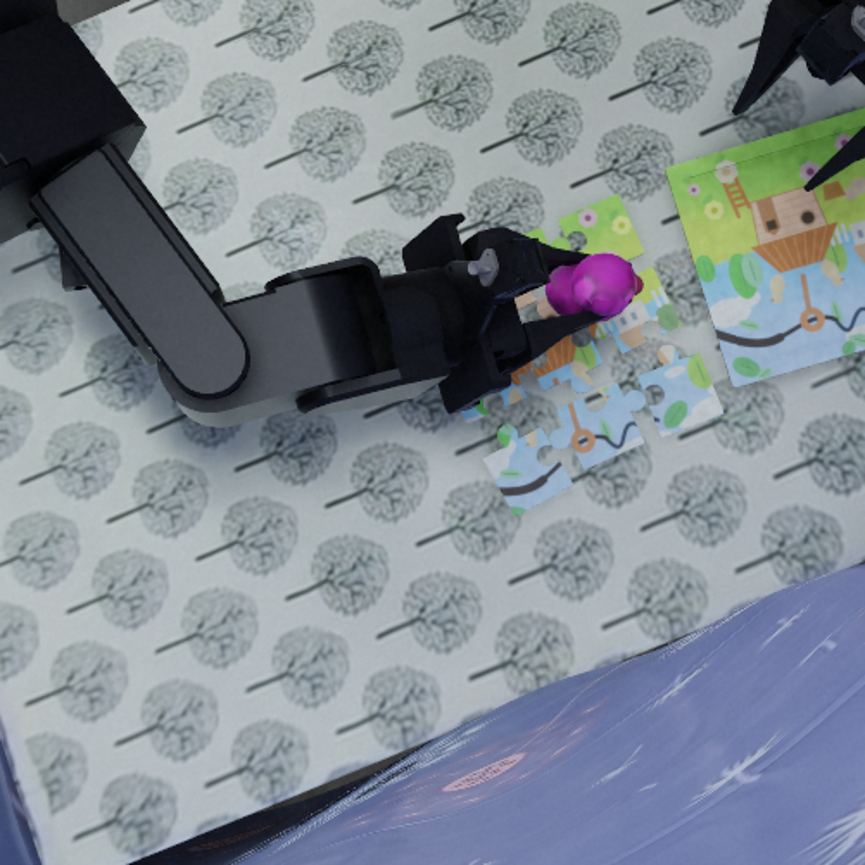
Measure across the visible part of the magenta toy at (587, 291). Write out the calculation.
Physical size ≈ 5.5 cm
Edge pixels: (549, 305), (636, 274)
Size in pixels = √((636 − 549)² + (305 − 274)²) = 92 px
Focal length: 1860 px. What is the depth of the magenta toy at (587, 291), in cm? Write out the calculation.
Distance from the camera = focal length × physical size / size in pixels = 1860 × 5.5 / 92 = 111.2 cm
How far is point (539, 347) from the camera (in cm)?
103.4
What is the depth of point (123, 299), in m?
0.98
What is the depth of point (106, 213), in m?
0.99
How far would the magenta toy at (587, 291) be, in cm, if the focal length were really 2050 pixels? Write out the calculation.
Distance from the camera = focal length × physical size / size in pixels = 2050 × 5.5 / 92 = 122.6 cm
